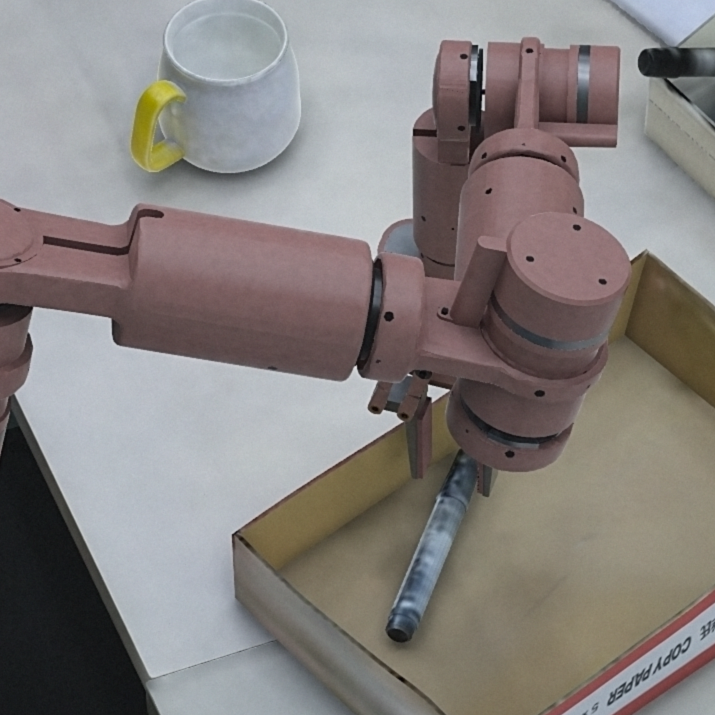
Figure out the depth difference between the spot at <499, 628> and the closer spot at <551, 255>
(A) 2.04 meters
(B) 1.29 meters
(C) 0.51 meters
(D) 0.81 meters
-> (C) 0.51 meters
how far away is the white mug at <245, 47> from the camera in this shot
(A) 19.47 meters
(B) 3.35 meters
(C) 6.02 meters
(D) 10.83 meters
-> (B) 3.35 meters
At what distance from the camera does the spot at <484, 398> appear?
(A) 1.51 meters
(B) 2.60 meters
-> (B) 2.60 meters
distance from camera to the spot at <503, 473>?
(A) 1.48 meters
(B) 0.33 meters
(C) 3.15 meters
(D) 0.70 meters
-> (C) 3.15 meters
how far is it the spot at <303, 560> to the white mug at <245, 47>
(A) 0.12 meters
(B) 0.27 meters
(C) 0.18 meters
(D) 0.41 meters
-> (D) 0.41 meters
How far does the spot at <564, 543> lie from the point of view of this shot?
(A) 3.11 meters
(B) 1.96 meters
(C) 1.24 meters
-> (A) 3.11 meters
